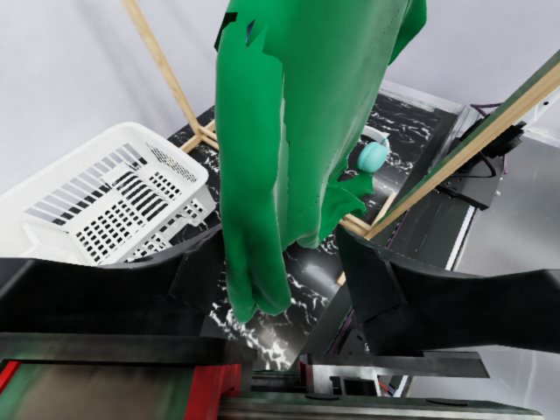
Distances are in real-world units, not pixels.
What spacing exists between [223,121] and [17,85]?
62.0 cm

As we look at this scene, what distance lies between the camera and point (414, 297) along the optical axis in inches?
2.66

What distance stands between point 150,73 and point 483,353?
39.39 inches

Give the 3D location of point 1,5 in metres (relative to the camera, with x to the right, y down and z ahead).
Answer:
(-0.471, -0.345, 0.316)

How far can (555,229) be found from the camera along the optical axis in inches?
17.23

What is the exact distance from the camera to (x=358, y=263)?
0.109m

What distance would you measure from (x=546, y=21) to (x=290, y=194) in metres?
0.858

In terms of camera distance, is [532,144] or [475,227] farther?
[532,144]

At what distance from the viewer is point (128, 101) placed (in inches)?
20.47

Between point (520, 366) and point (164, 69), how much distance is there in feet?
3.073

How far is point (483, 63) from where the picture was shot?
57.5 cm

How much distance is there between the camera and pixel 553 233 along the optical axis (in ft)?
1.425

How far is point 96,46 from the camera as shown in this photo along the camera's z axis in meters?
0.423

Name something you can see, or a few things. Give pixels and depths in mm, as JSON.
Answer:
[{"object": "wooden rack", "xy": [500, 115], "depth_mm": 156}, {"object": "white plastic basket", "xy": [44, 240], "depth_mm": 407}]

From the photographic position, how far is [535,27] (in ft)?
1.575

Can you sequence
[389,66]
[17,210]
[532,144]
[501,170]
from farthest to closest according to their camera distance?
[389,66] > [532,144] > [501,170] > [17,210]

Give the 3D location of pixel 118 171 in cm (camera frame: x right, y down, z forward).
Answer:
(-43.8, -10.6, 50.6)

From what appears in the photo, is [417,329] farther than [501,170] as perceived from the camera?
No
